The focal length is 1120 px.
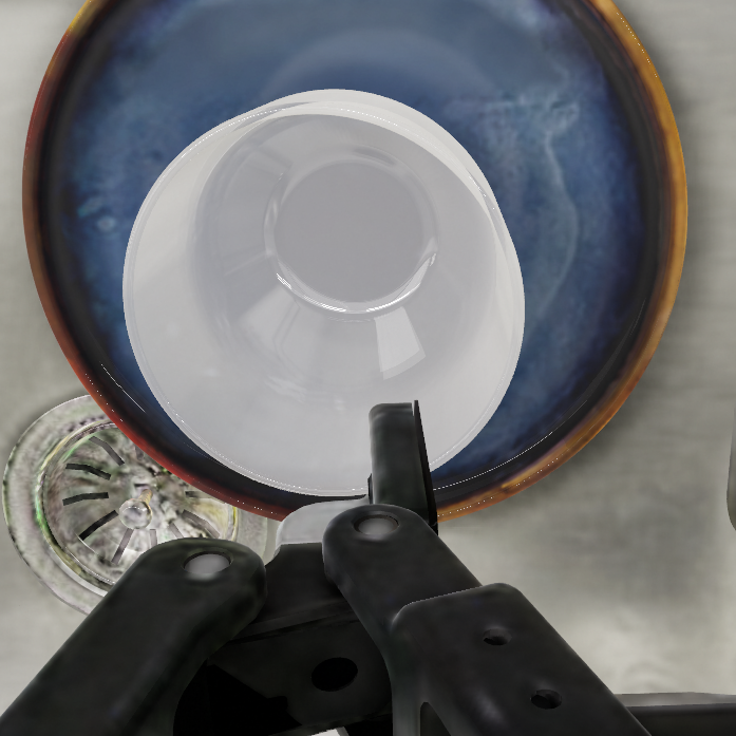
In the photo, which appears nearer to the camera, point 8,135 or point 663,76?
point 663,76

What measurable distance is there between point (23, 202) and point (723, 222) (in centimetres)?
24.0

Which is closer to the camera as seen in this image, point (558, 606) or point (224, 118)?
point (224, 118)

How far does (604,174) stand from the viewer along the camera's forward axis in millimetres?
374

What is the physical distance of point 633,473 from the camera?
0.43 metres

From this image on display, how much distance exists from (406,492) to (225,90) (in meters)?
0.27

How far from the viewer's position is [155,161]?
388mm

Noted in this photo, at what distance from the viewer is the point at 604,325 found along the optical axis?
392 mm

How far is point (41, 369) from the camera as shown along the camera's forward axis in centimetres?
43.9

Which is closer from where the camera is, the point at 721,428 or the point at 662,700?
the point at 662,700

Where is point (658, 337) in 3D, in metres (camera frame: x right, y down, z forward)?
(0.099, -0.010, 0.379)

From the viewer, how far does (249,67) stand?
1.225 ft

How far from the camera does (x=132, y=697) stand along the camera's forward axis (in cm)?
9.5

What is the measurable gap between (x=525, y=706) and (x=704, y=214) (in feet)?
1.08

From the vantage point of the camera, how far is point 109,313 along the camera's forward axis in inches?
16.06

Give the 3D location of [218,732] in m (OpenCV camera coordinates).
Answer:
(-0.016, 0.038, 0.115)

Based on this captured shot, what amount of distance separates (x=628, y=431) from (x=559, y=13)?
0.15 m

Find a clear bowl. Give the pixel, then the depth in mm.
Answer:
[310,196], 384 mm
